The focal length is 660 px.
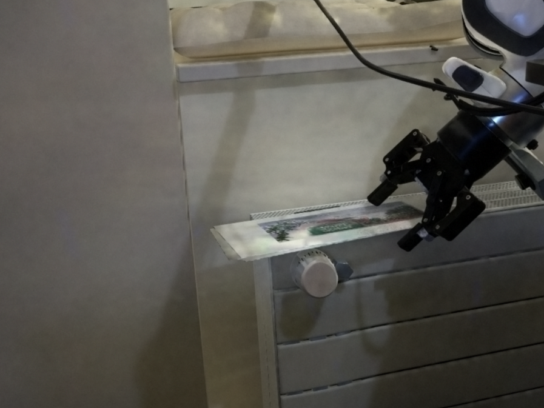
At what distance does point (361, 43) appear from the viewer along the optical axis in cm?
91.1

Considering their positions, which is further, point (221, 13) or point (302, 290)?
point (221, 13)

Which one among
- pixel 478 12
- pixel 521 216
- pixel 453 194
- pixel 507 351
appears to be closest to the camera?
pixel 478 12

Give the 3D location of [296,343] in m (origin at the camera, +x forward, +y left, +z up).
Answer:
(0.820, -0.031, -0.172)

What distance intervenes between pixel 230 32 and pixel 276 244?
287 millimetres

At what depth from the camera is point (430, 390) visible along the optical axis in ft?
2.922

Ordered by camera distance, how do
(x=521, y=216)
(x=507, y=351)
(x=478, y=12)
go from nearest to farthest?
(x=478, y=12) < (x=521, y=216) < (x=507, y=351)

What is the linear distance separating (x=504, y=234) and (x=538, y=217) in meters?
0.051

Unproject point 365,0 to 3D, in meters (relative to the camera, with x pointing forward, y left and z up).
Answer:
(1.219, -0.173, 0.375)

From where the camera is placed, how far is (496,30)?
0.696 metres

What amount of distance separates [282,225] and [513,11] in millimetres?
357

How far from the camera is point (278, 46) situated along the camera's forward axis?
87.7 centimetres

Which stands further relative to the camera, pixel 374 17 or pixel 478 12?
pixel 374 17

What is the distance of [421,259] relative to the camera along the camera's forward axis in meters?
0.835

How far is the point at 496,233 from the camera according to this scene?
2.792 ft

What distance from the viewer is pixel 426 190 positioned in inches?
30.50

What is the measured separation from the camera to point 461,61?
0.722 m

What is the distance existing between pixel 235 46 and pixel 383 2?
1.489 ft

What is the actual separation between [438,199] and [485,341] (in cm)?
25.5

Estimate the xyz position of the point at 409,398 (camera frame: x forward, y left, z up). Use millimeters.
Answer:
(885, -183, -260)

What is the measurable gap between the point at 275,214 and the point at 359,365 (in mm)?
223

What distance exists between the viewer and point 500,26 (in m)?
0.690

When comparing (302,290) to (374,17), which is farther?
(374,17)
